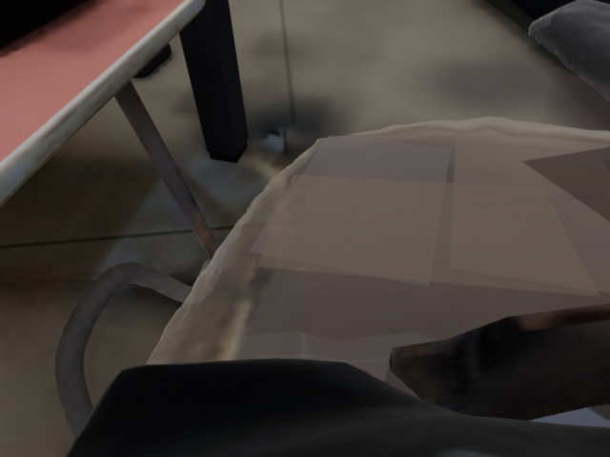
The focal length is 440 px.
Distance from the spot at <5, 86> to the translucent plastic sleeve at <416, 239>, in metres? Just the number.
0.254
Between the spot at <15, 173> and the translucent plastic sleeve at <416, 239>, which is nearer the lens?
spot at <15, 173>
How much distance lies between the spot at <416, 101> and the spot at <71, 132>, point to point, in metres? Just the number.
0.577
